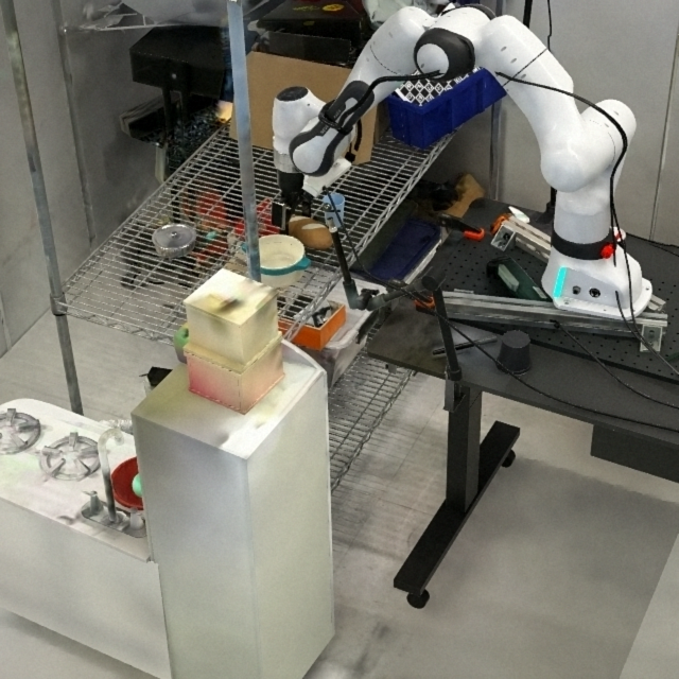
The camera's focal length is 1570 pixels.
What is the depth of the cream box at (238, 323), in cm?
298.6
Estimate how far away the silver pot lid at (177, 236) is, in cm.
345.4
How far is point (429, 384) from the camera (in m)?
4.248
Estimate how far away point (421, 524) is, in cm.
384.3
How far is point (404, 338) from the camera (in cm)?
319.5
